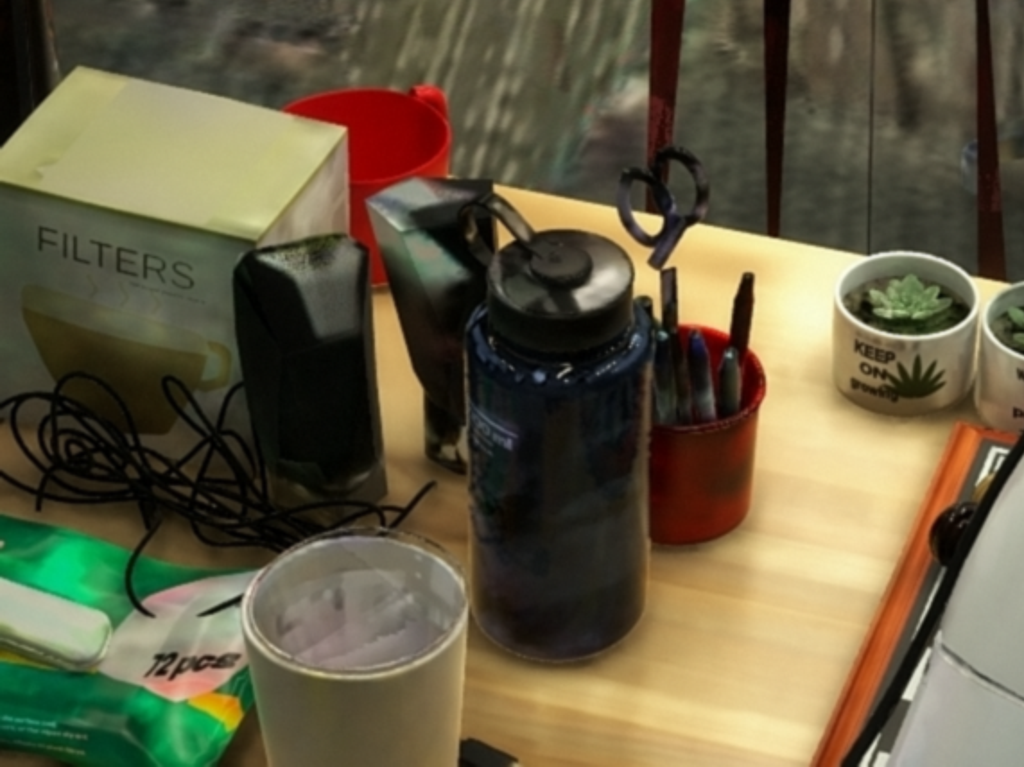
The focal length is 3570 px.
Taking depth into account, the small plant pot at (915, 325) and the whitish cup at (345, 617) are 0.4 metres apart.
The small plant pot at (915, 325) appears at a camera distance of 1.9 metres.
